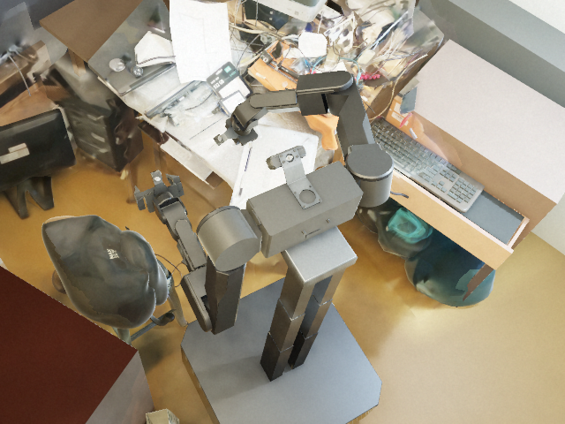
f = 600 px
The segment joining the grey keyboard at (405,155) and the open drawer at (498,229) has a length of 0.40 m.
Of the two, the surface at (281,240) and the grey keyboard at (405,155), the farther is the grey keyboard at (405,155).
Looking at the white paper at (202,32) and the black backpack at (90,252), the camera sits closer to the black backpack.
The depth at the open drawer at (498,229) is 2.03 m.
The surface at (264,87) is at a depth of 2.26 m.
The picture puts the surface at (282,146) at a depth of 2.11 m.
